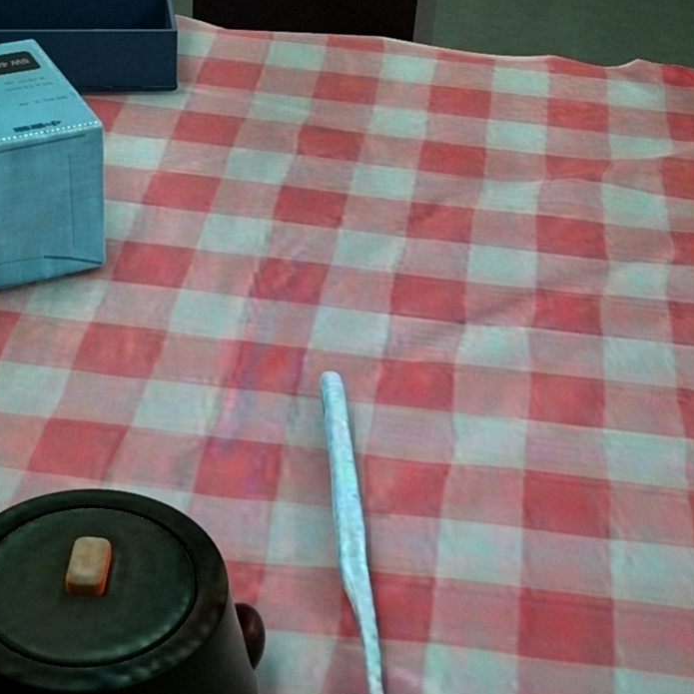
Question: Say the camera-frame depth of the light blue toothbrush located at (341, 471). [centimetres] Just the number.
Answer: 55.1

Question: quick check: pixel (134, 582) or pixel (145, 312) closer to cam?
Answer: pixel (134, 582)

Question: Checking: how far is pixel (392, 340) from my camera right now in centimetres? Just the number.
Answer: 64.2

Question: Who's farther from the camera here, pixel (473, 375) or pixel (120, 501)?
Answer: pixel (473, 375)

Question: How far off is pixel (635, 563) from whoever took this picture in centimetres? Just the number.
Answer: 54.8

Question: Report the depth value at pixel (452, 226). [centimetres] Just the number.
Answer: 71.6

